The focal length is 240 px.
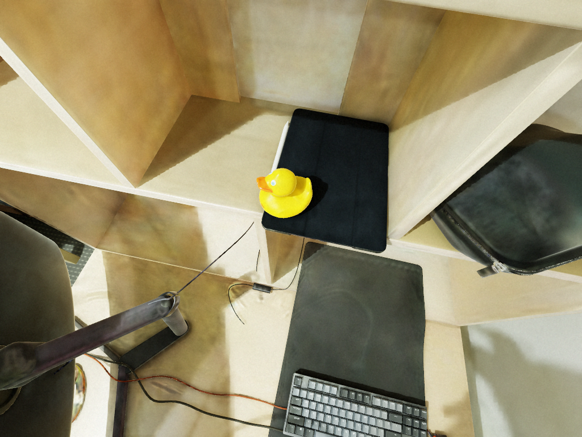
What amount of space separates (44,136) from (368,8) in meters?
0.533

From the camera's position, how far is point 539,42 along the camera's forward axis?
0.148 metres

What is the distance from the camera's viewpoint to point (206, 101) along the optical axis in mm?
458

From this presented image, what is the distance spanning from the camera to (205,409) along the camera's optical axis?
2.063ft

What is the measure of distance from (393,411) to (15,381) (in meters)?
0.770

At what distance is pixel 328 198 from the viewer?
35.5 cm

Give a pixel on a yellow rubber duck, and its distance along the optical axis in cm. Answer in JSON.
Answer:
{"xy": [289, 202], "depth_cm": 31.9}

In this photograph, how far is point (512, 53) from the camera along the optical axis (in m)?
0.169

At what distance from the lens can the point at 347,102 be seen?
0.416 meters

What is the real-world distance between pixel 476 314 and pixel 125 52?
937 mm

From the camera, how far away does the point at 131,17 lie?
299mm

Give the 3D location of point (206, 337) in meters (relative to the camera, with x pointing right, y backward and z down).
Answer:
(-0.249, -0.706, 0.351)

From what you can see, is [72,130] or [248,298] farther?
[248,298]

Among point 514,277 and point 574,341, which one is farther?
point 574,341

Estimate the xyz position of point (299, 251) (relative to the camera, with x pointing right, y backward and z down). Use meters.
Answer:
(0.028, -0.824, 0.114)

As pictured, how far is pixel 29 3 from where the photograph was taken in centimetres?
19.9

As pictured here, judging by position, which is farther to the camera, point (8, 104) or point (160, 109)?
point (8, 104)

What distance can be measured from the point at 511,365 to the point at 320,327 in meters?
0.799
